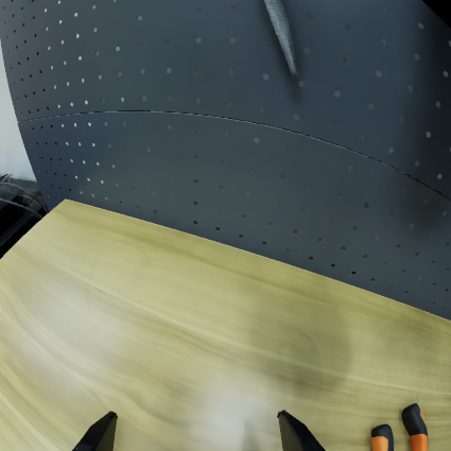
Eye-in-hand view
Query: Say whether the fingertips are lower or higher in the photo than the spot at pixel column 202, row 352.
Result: Lower.
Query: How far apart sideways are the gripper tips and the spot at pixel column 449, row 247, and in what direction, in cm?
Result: Right: 23.2 cm.
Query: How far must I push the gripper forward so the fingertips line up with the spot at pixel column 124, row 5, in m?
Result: 0.081 m.
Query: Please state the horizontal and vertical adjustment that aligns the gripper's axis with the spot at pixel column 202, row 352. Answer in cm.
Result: Right: 0.3 cm; down: 1.2 cm.
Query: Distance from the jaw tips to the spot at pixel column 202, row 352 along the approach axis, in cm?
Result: 7.1 cm.
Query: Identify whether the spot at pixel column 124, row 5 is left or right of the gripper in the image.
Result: Left.
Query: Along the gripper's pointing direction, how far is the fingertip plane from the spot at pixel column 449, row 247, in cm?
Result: 4.9 cm.
